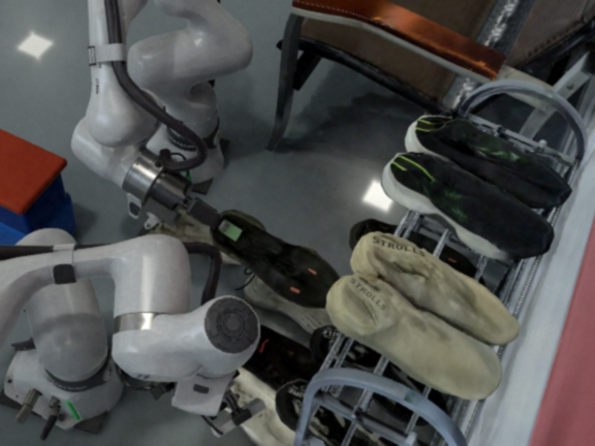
**Question:** Range to the dark shoe at 291,262, in m?
**Answer:** 1.48 m or so.

**Question:** Work out how far the metal shoe rack at 438,418 is from the camera's viewpoint. (in m)
**Answer:** It's roughly 0.93 m from the lens.

**Question:** Which is at a greater distance from the camera, the beige shoe at 468,362 or the spot at pixel 296,155?
**Answer:** Farther: the spot at pixel 296,155

**Question:** What is the distance between the camera and the spot at pixel 288,331, in m?
**Answer:** That's 1.67 m.

**Question:** Camera-wise, the spot at pixel 361,179 or the spot at pixel 92,156, which is closer?
**Answer:** The spot at pixel 92,156 is nearer the lens.

**Question:** The spot at pixel 265,126 vs the spot at pixel 464,203: is the first one nearer the camera? Write 1 for yes and 0 for no.
**Answer:** 0

